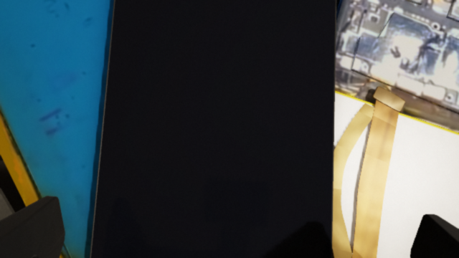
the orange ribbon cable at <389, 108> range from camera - 158 mm
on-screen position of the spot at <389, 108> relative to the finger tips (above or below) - above
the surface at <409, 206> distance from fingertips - 72 mm
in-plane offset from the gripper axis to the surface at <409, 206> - right 58 mm, down 23 mm
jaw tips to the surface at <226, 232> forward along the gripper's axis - 21 mm
